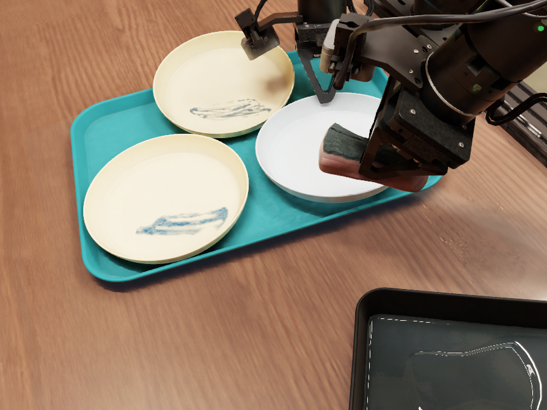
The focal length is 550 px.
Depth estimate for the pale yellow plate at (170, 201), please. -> Approximately 24.7 inches.
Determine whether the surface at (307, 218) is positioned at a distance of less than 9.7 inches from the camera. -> No.
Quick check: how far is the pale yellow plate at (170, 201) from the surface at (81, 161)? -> Approximately 5.5 inches.
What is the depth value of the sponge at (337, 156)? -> Approximately 18.8 inches.
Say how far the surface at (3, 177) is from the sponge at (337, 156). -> Approximately 17.7 inches.
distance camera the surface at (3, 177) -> Approximately 27.5 inches.
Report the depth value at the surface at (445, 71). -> Approximately 15.2 inches.
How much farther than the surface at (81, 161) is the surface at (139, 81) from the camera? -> Approximately 4.6 inches.
